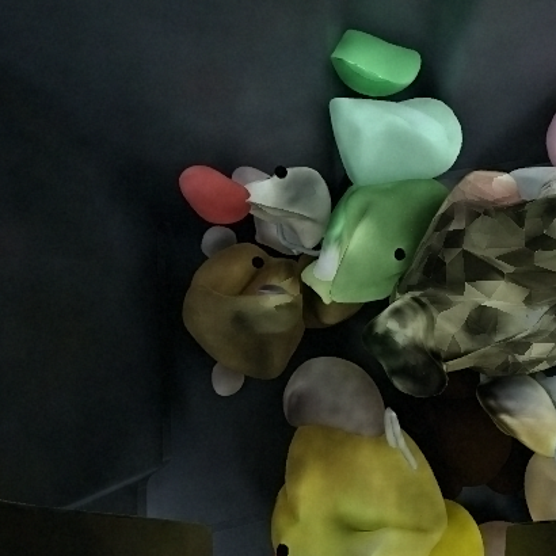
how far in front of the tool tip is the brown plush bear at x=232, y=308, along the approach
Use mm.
29
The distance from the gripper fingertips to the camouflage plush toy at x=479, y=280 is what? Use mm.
64
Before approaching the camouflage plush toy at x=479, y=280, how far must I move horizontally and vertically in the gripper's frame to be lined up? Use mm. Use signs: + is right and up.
(+26, +58)
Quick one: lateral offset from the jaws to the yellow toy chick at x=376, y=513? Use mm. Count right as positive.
+5
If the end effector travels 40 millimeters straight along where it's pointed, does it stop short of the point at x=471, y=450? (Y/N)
N
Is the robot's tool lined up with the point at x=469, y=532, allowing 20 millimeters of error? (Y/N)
N
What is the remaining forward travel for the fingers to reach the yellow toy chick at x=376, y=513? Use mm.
6
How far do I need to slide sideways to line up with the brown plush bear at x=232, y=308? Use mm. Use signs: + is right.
-34
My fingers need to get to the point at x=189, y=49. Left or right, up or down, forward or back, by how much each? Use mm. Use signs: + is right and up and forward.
(-39, +111, +18)
